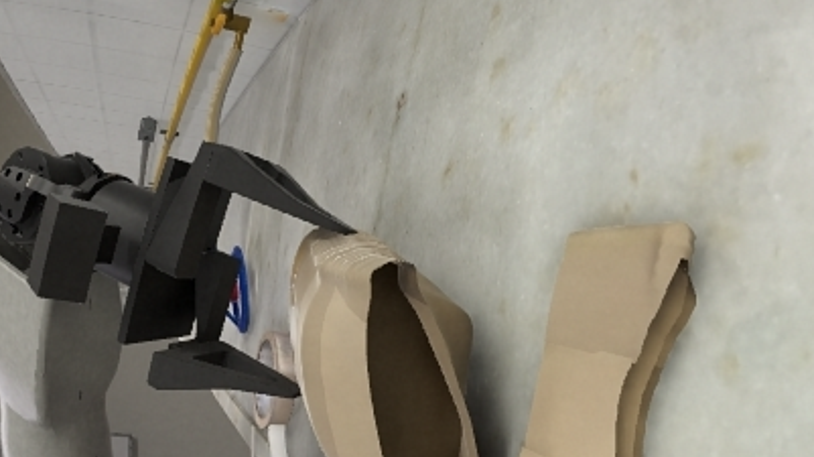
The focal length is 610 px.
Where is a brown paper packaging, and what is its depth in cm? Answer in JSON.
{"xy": [413, 384], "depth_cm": 25.0}
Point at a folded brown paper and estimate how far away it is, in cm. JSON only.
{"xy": [569, 441], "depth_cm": 20.3}
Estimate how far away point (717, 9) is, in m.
0.181
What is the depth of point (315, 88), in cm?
61.2
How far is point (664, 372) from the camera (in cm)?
19.1
